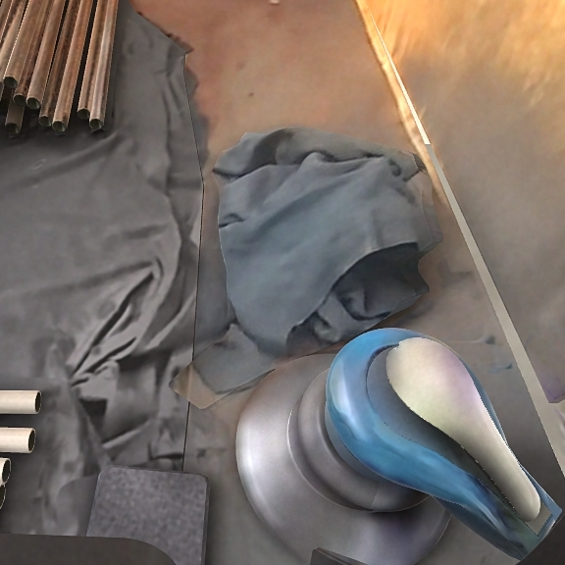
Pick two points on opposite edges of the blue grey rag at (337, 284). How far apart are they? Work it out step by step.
Physical size ≈ 13.3 cm
Endpoints: (224, 261), (415, 300)
Size in the image = √((415 − 224)² + (300 − 261)²) = 195 px
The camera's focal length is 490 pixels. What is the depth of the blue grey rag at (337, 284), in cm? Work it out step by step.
Distance from the camera = focal length × physical size / size in the image = 490 × 13.3 / 195 = 33.4 cm
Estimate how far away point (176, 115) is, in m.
0.467
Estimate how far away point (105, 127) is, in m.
0.451
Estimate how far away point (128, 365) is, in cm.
30.8
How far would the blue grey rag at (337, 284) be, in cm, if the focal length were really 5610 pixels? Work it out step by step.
Distance from the camera = focal length × physical size / size in the image = 5610 × 13.3 / 195 = 382.6 cm
